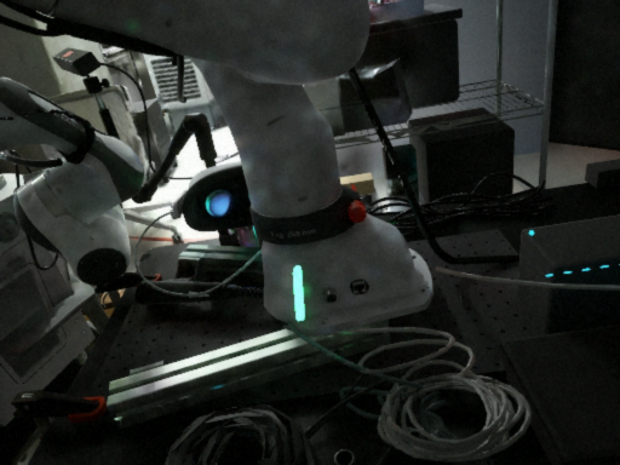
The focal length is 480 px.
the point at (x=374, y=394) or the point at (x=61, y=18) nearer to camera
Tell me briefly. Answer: The point at (x=61, y=18) is closer.
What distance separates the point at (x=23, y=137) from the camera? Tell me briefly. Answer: 53.7 cm.
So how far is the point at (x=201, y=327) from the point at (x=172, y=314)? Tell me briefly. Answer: Somewhere around 6.7 cm.
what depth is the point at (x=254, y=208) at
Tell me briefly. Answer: The camera is 56.4 cm from the point at (x=254, y=208).
